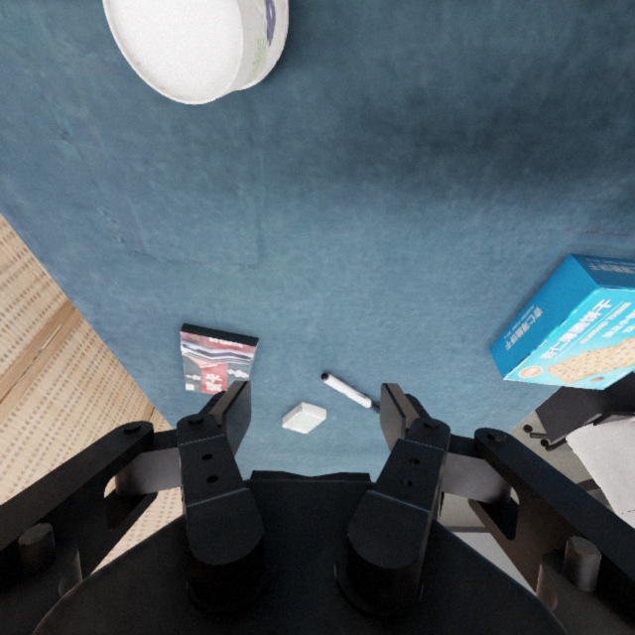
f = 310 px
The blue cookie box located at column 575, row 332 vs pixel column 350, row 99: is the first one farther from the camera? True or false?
true

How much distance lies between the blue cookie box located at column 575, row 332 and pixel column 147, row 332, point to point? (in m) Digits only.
0.508

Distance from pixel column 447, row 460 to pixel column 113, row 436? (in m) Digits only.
0.104

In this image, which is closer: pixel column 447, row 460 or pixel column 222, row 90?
pixel column 447, row 460

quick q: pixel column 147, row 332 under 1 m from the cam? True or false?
true

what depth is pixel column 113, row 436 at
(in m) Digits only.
0.095

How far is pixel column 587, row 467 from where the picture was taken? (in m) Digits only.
0.614

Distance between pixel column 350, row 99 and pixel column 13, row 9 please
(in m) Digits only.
0.216

